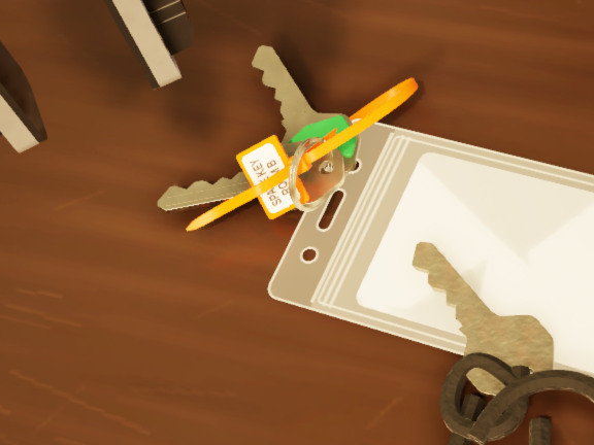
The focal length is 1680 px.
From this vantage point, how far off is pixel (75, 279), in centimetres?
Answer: 49.5 centimetres
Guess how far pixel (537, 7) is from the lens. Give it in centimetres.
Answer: 49.9 centimetres
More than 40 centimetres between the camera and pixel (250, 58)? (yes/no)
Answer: yes
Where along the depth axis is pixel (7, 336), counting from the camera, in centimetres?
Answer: 49.1 centimetres
